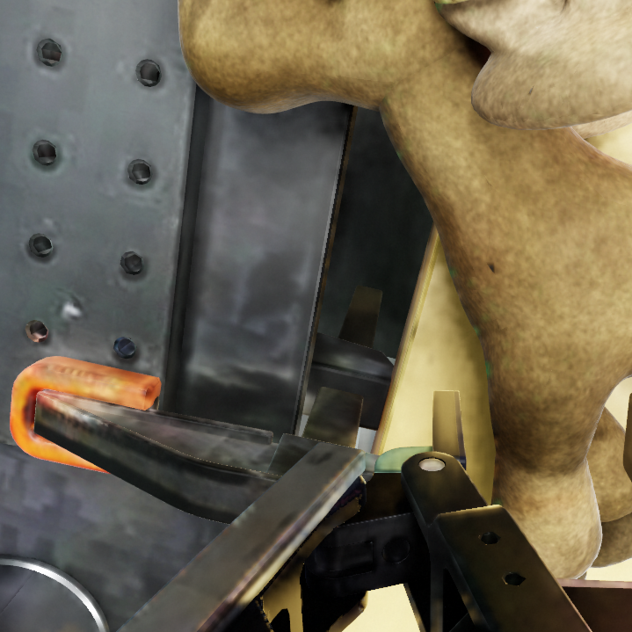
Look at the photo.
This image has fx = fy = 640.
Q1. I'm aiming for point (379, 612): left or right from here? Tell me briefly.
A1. Relative to my fingers, point (379, 612) is on my left.

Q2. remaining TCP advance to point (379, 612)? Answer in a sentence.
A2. The forward offset of point (379, 612) from the gripper's fingertips along the approach axis is 32 millimetres.

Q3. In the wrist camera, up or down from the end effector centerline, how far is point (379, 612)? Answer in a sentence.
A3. The up/down move of the end effector in its own frame that lines it up with point (379, 612) is 89 millimetres down.

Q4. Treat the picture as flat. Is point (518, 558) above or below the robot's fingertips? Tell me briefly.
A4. In the picture, point (518, 558) is below the robot's fingertips.

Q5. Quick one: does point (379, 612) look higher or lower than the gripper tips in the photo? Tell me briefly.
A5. Point (379, 612) is lower in the photo.

